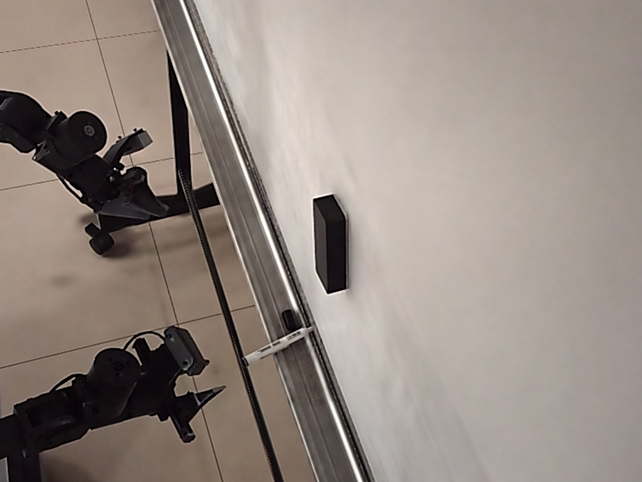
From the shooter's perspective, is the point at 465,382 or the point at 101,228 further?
the point at 101,228

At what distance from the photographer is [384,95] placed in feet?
2.585

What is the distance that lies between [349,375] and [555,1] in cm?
80.1

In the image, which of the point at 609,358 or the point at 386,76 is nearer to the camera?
the point at 609,358

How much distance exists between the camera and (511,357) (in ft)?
2.161

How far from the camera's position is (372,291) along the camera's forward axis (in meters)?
0.991

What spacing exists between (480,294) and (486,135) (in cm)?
14.4

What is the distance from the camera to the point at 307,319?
140.1cm

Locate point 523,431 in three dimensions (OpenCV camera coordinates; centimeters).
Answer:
(15.8, 14.9, 67.1)

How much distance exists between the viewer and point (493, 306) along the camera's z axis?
66.8cm

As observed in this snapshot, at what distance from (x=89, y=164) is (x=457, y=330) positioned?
0.709m

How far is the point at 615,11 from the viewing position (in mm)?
428

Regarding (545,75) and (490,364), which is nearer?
(545,75)

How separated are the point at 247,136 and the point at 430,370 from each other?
776 mm

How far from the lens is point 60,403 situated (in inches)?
43.62

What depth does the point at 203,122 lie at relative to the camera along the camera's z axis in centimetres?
162.0

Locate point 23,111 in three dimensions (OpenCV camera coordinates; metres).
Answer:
(-0.414, -0.180, 1.209)
